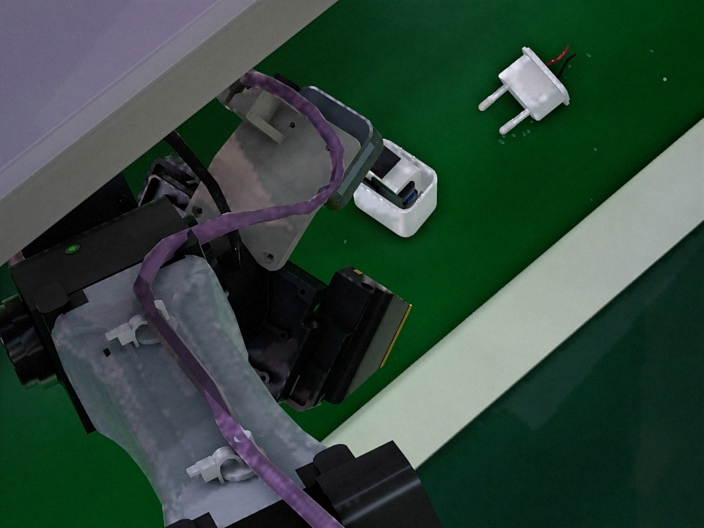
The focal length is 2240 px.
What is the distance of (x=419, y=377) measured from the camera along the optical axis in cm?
111.8

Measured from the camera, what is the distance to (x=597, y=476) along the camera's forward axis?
1.097 meters

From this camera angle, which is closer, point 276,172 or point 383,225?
point 276,172

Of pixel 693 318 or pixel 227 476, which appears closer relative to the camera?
pixel 227 476

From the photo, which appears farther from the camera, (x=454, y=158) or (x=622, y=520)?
(x=454, y=158)

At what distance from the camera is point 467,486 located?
1097 mm

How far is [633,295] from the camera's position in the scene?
113.5 centimetres

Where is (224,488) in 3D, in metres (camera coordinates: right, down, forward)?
(-0.039, 0.068, 0.681)

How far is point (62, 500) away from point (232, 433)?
441 mm

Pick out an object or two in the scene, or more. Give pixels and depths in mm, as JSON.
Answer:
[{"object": "white adapter shell", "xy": [410, 223], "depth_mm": 1141}, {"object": "white adapter plug", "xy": [533, 91], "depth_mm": 1172}]

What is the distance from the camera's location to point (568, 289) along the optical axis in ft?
3.721

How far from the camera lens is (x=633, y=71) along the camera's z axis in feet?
3.915

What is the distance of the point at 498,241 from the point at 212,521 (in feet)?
1.676

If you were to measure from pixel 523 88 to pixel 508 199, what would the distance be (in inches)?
2.34

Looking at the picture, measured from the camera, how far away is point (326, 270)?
45.39 inches

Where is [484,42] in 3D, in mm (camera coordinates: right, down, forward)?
(71, -119, 1203)

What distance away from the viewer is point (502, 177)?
1171mm

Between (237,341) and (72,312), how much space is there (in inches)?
2.35
